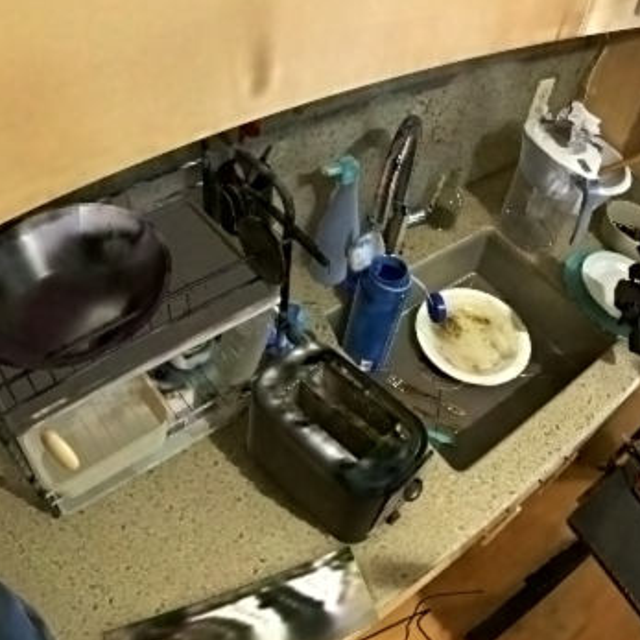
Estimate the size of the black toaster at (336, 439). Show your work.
Physical size: about 26.9 cm
Edges: (266, 369), (402, 505)
Apparent size = sqrt((402 - 266)^2 + (505 - 369)^2) = 192 px
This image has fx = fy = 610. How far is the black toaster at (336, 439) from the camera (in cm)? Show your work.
Distance from the camera = focal length * physical size / apparent size = 610 * 26.9 / 192 = 85.5 cm
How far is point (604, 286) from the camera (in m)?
1.205
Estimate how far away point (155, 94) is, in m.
0.414
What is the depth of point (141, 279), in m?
0.735
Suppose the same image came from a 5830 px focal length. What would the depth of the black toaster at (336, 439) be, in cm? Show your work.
Distance from the camera = focal length * physical size / apparent size = 5830 * 26.9 / 192 = 816.8 cm
